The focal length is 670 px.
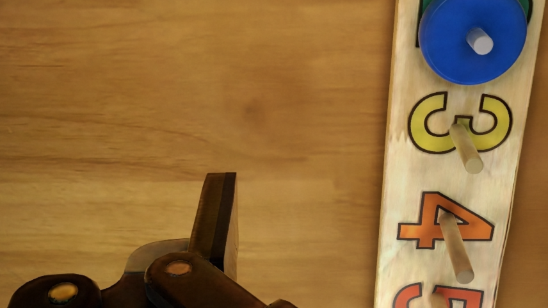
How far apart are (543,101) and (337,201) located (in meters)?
0.10

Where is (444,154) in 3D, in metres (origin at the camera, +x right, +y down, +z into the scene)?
(0.070, 0.000, 0.271)

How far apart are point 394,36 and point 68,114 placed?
0.14 m

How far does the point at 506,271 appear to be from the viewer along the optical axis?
0.31 meters

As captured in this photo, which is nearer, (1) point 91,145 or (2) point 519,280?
(1) point 91,145

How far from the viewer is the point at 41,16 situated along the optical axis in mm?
265

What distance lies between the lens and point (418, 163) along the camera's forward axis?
0.896 ft

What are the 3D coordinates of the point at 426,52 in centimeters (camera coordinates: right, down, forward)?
(5.6, -3.7, 24.3)

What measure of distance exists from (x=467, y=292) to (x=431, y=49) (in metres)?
0.12

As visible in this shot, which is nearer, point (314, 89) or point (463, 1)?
point (463, 1)

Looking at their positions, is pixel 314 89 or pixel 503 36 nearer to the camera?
pixel 503 36

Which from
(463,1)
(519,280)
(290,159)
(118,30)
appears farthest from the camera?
(519,280)

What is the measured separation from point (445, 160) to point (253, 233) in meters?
0.09

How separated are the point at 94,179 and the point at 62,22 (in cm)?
7.0

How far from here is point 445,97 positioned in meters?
0.26

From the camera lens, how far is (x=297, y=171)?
29.0 cm

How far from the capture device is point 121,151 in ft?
0.95

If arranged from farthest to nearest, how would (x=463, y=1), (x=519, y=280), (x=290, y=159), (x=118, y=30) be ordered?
(x=519, y=280) > (x=290, y=159) > (x=118, y=30) > (x=463, y=1)

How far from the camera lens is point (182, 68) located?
272mm

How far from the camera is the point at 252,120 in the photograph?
11.05 inches

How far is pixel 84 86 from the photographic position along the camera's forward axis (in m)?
0.28

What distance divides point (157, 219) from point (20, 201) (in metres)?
0.06

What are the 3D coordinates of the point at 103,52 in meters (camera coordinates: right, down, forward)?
(-0.069, -0.041, 0.271)
